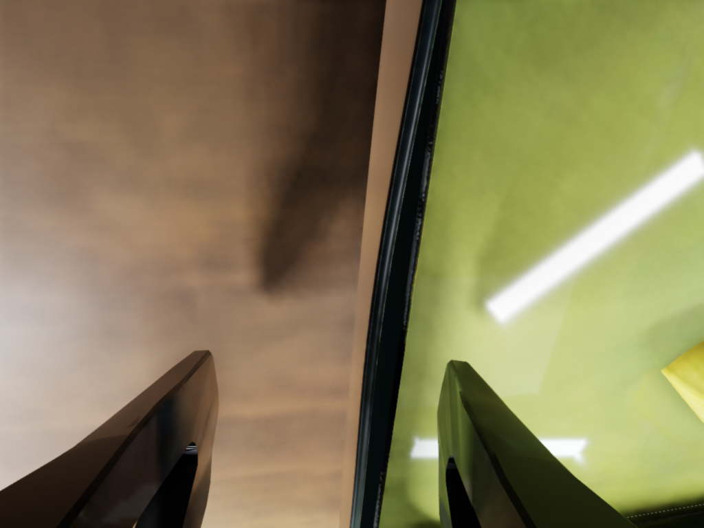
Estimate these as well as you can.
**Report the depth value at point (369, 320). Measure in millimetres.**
approx. 65 millimeters

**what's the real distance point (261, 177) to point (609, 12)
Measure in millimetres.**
approx. 62 millimeters

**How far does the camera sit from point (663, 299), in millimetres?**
approx. 123 millimeters

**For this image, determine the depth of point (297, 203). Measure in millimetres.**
approx. 105 millimeters

